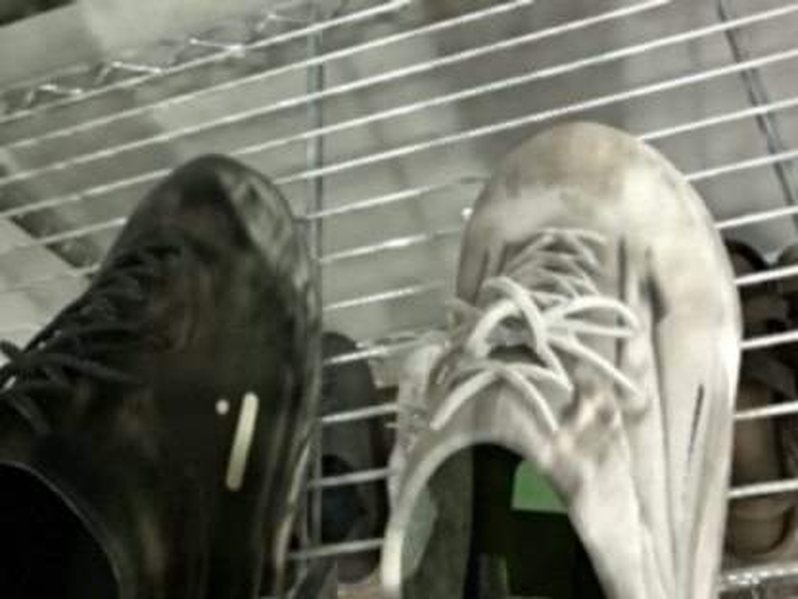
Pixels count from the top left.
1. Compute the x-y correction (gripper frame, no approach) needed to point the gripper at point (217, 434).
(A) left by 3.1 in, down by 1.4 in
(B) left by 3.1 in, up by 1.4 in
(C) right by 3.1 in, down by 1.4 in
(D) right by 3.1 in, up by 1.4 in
(B) left by 3.1 in, up by 1.4 in
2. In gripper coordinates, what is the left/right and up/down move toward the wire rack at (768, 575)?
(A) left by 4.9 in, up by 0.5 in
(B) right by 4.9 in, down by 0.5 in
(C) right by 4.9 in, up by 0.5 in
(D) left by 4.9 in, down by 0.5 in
(B) right by 4.9 in, down by 0.5 in
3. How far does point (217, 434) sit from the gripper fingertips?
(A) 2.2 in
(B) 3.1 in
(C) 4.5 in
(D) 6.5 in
(C) 4.5 in
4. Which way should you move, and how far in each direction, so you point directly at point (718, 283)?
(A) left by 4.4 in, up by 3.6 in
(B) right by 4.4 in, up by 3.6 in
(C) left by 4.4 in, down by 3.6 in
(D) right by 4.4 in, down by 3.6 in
(B) right by 4.4 in, up by 3.6 in
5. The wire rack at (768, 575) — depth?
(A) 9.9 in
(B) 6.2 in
(A) 9.9 in
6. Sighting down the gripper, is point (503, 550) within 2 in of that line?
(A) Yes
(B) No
(A) Yes
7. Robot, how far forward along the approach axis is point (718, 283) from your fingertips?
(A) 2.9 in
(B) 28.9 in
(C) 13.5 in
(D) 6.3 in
(A) 2.9 in
